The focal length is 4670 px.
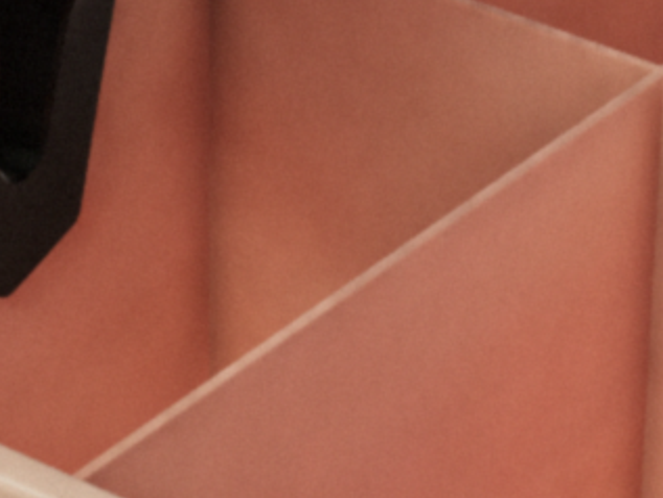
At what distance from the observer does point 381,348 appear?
448mm

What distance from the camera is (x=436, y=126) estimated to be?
49.9 centimetres

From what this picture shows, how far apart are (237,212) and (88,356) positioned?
24mm

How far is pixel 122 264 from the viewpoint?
515 mm

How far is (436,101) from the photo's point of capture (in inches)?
19.61

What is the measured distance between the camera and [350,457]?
1.476 feet

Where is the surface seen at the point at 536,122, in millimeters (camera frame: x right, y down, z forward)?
(22, -13, 490)

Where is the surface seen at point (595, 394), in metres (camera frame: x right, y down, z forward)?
(0.027, 0.015, 0.487)

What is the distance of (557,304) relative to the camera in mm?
474

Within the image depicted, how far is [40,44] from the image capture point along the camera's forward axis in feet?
1.57

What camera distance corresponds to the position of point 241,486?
0.43 m

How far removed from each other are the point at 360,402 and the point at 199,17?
0.08 meters

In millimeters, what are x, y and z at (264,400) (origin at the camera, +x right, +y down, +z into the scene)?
(-6, 14, 433)

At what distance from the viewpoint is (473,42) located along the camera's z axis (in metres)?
0.49
